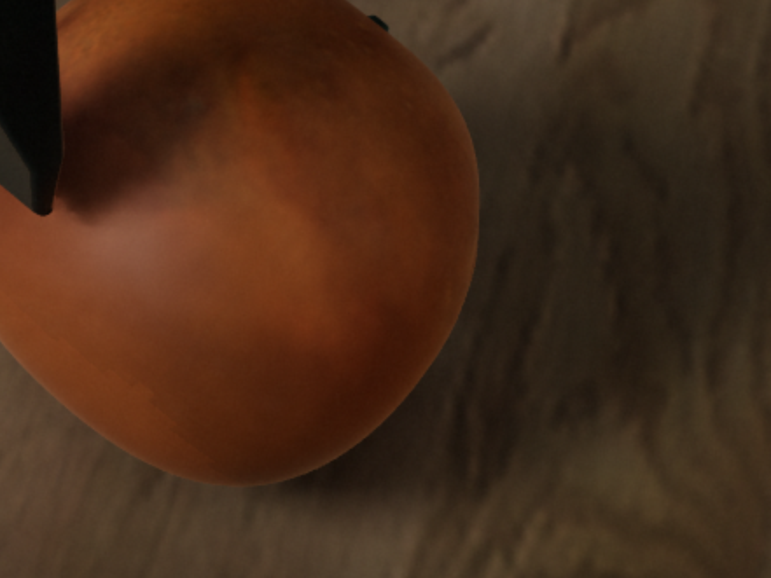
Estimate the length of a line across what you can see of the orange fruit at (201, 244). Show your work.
Actual size ≈ 7.1 cm
Opposite edges: (76, 415), (370, 15)
Size in pixels = √((370 − 76)² + (415 − 15)²) = 496 px
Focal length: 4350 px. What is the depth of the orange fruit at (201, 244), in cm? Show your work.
Distance from the camera = focal length × actual size / size in pixels = 4350 × 7.1 / 496 = 62.3 cm
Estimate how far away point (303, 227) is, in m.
0.605
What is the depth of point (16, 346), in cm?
62.6
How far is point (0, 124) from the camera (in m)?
0.577
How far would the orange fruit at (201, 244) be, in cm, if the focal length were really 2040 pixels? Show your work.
Distance from the camera = focal length × actual size / size in pixels = 2040 × 7.1 / 496 = 29.2 cm
